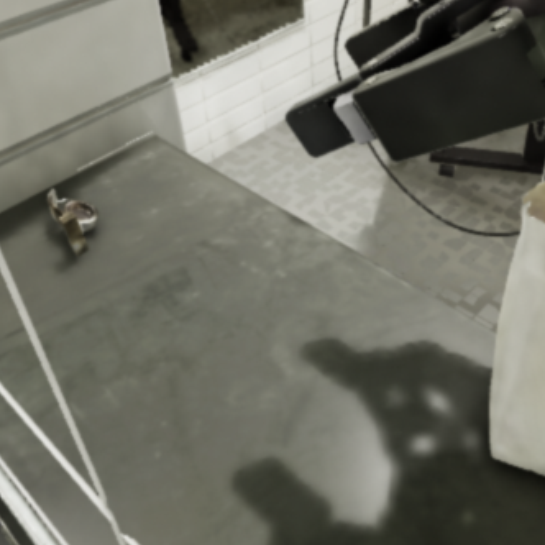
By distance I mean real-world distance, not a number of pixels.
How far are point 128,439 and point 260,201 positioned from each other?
17.8 cm

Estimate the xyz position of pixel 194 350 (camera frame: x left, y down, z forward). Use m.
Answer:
(0.039, 0.038, 0.349)

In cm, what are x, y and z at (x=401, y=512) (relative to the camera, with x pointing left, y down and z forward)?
(-5.1, 9.5, 27.8)

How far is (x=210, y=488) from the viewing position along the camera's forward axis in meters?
0.294

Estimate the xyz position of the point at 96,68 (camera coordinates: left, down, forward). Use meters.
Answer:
(0.116, -0.134, 0.447)

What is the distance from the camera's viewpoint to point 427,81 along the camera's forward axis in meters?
0.190

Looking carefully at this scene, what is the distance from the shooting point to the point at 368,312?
35.7 cm

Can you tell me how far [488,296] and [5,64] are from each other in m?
1.384

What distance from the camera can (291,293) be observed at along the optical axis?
0.373m

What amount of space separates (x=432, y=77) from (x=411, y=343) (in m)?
0.178

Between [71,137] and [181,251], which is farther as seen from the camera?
[71,137]

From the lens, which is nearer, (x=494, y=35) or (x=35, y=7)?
(x=494, y=35)

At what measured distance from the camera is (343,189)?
1955mm

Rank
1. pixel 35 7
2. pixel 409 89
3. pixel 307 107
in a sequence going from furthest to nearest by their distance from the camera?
pixel 35 7
pixel 307 107
pixel 409 89

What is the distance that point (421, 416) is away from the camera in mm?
309

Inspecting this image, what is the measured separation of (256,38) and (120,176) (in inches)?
65.52

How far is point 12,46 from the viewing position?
401 millimetres

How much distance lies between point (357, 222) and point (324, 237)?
145.6cm

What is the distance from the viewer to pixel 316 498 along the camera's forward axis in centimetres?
28.6

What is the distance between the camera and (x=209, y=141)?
207.3 cm

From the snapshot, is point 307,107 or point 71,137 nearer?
point 307,107

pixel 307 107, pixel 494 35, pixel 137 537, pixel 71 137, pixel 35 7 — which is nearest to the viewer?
pixel 494 35

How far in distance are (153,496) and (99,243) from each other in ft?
0.569
